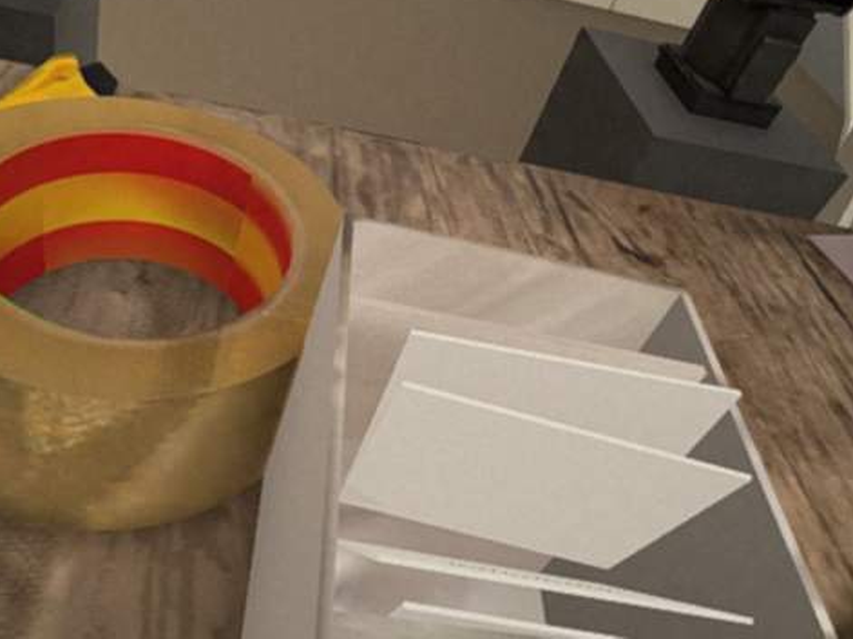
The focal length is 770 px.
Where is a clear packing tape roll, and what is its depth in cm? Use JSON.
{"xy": [122, 435], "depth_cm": 16.0}
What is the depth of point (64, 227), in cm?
23.1
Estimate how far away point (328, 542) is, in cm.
10.1
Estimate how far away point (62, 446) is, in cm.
16.1
